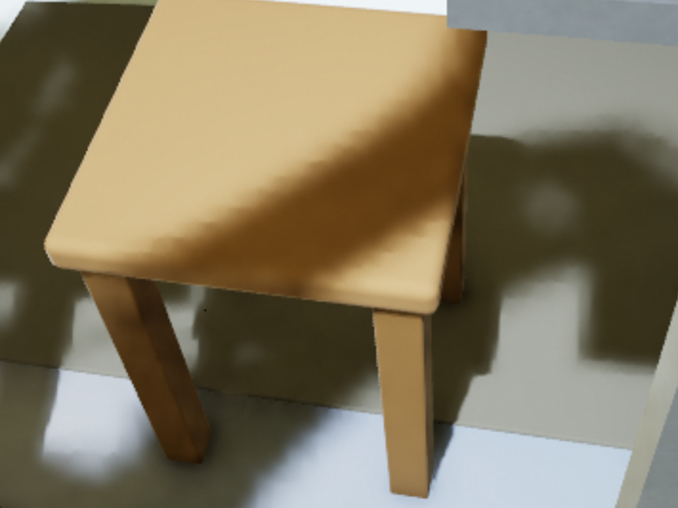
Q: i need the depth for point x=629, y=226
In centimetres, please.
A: 94.0
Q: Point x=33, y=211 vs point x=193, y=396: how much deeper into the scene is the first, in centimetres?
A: 21.2
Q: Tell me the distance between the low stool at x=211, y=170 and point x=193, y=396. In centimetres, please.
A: 22.7
